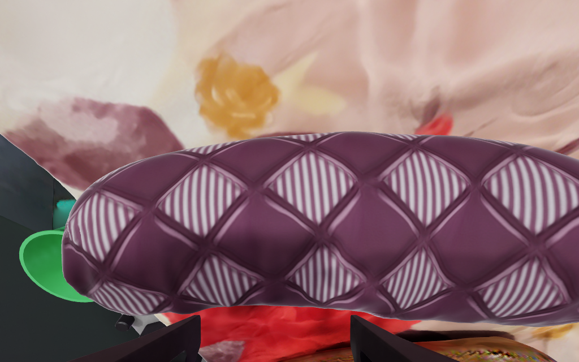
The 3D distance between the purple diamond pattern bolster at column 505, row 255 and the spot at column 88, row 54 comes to 14.9 inches.
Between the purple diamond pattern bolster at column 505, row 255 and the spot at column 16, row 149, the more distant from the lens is the spot at column 16, row 149.
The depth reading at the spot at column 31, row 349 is 41.3 inches.
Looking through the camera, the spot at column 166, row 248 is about 6.8 inches away.
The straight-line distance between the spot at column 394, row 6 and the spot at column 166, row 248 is 10.9 inches.
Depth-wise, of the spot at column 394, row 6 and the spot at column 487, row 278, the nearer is the spot at column 487, row 278.
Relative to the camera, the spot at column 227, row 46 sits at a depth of 9.0 inches.
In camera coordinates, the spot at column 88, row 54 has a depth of 8.2 inches.
